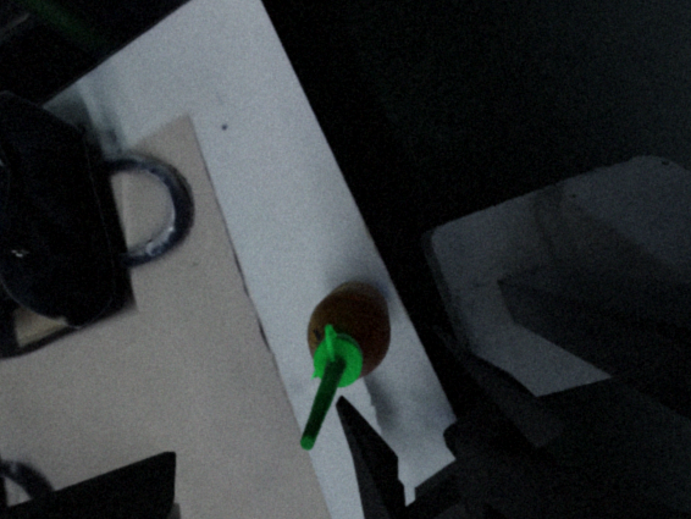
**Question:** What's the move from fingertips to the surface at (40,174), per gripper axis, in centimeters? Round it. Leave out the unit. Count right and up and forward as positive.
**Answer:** [-26, 14, 16]

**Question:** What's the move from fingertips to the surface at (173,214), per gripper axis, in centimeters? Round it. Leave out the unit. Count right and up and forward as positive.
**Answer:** [-16, 11, 19]

